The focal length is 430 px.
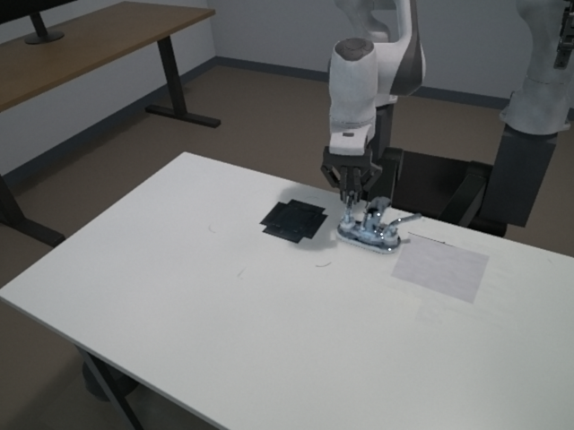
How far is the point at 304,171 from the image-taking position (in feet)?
8.133

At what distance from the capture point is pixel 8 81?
1837 millimetres

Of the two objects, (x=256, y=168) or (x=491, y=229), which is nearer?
(x=491, y=229)

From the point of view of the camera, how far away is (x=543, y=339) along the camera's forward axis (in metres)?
0.736

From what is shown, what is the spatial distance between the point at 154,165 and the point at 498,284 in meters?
2.213

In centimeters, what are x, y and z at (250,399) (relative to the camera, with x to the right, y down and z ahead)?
(-5.7, 29.3, 68.4)

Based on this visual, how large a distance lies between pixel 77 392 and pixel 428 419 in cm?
131.1

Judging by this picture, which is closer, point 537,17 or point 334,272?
point 334,272

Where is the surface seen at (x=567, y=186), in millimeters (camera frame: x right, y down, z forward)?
(1437, -145, 2221)

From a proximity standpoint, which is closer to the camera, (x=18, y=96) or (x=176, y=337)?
(x=176, y=337)

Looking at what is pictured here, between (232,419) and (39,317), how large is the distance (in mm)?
449

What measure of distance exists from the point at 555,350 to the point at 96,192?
2.332m

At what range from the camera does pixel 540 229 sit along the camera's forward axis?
1989 millimetres

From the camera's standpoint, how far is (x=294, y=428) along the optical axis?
0.646 metres

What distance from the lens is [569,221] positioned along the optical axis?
2.019 meters

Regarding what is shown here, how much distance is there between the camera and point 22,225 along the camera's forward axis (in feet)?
7.214

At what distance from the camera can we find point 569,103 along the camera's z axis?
117.9 centimetres
